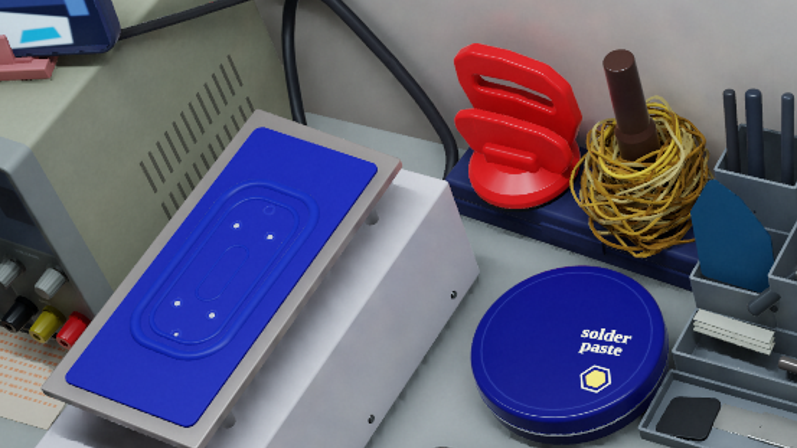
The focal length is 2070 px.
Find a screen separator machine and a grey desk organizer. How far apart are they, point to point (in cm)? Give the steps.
Screen separator machine: pixel (310, 236), depth ≈ 93.6 cm
Grey desk organizer: pixel (748, 332), depth ≈ 96.7 cm
Difference in the image plane ≈ 20.4 cm
Depth difference = 96.7 - 93.6 = 3.1 cm
Total distance = √(difference in the image plane² + depth difference²) = √(20.4² + 3.1²) = 20.6 cm
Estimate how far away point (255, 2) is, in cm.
108.8
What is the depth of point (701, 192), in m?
0.999
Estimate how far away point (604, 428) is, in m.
0.963
